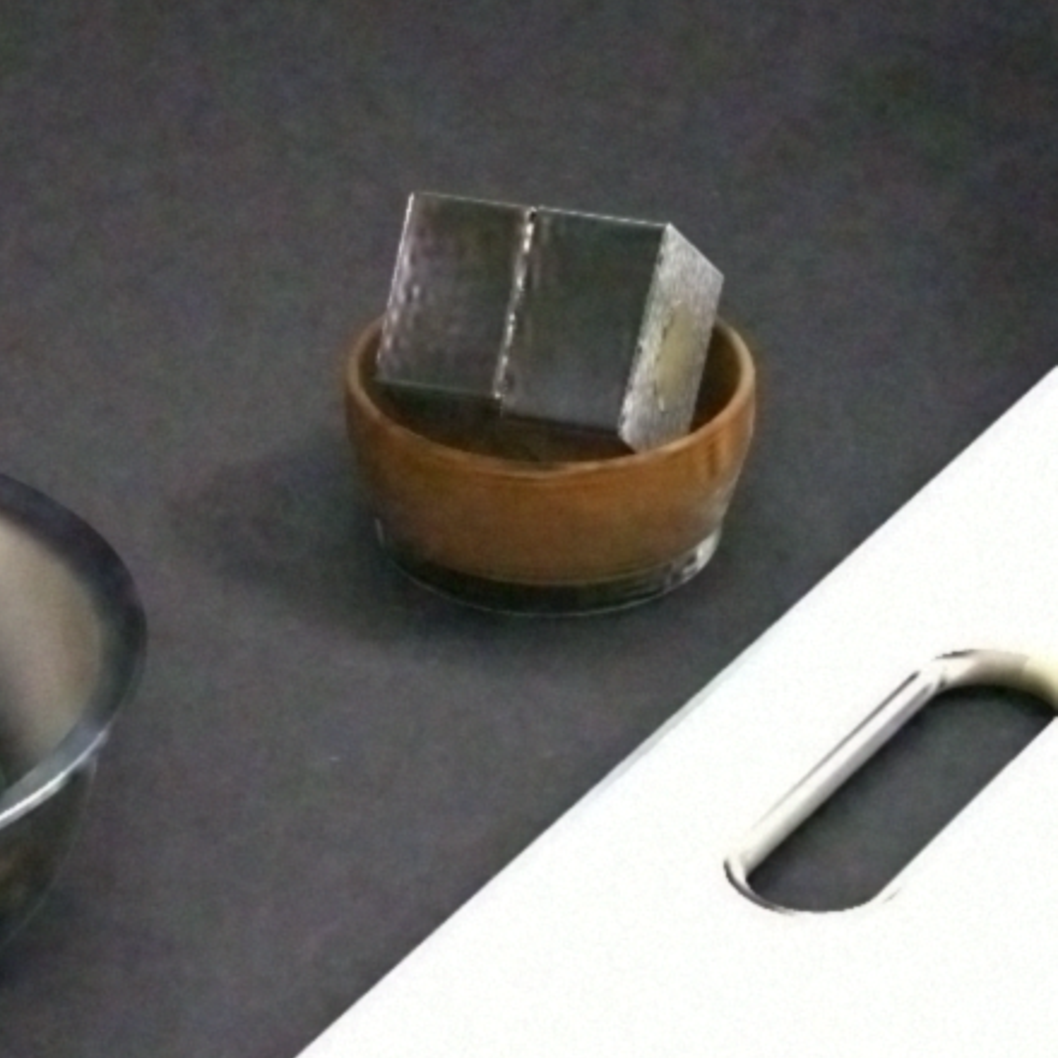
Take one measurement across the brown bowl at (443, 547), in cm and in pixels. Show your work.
Physical size ≈ 6.1 cm
Edge pixels: (356, 463), (742, 466)
Size in the image = √((742 − 356)² + (466 − 463)²) = 386 px
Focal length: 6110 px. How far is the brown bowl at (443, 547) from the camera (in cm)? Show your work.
Distance = focal length × physical size / size in the image = 6110 × 6.1 / 386 = 96.6 cm
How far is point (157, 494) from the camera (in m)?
1.011
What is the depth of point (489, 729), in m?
0.946
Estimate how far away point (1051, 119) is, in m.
1.121
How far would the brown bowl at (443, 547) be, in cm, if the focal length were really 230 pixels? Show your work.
Distance = focal length × physical size / size in the image = 230 × 6.1 / 386 = 3.6 cm
